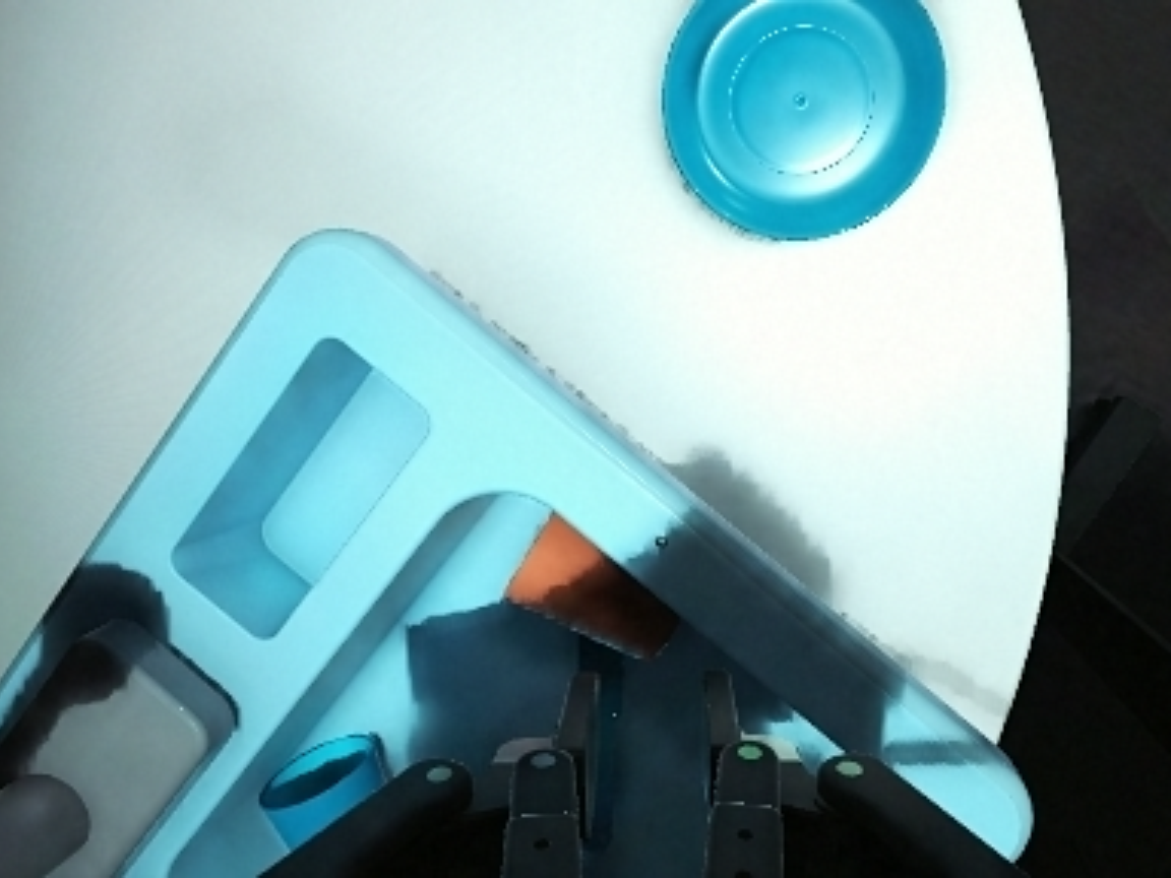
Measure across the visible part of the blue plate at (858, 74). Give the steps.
True size: about 9.8 cm
Opposite edges: (661, 120), (941, 120)
Apparent size = 941 - 661 = 280 px
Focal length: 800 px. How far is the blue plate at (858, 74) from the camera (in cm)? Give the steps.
Distance = focal length * true size / apparent size = 800 * 9.8 / 280 = 28.0 cm
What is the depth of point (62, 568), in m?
0.359
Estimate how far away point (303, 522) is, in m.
0.274
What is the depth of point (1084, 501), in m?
1.228
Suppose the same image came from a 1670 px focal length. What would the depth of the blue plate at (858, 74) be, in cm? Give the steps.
Distance = focal length * true size / apparent size = 1670 * 9.8 / 280 = 58.5 cm
